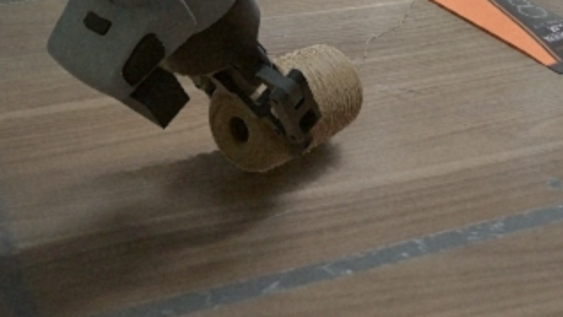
Input: Which is the more faraway one, the spot at (x=273, y=43) or the spot at (x=163, y=135)?
Output: spot at (x=273, y=43)
Input: I'd like the distance from the camera to the spot at (x=55, y=268). [millimeters] Leave out the unit.
Output: 669
Input: Quick one: depth of the spot at (x=133, y=156) in millimeters? Leave out the unit.
Output: 784
Input: Identify the one closer to the camera: the spot at (x=215, y=314) or the spot at (x=245, y=172).
Output: spot at (x=215, y=314)
Input: please estimate depth for the spot at (x=278, y=277)
[millimeters] Leave out the unit.
Output: 678
